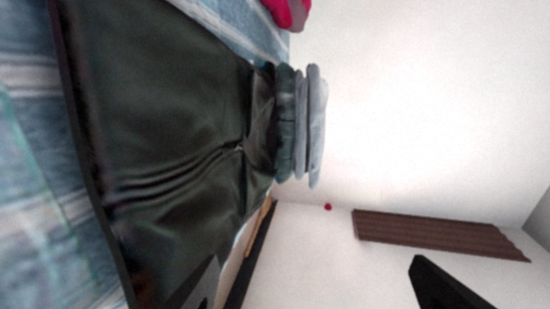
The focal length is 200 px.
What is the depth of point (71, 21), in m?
0.09
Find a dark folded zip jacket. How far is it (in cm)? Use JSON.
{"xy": [156, 186], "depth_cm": 13.4}
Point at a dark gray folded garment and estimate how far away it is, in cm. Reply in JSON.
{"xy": [285, 102], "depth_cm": 42.7}
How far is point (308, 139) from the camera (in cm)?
43.9
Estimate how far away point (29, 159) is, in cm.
10.1
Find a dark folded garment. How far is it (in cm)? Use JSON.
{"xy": [271, 129], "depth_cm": 44.5}
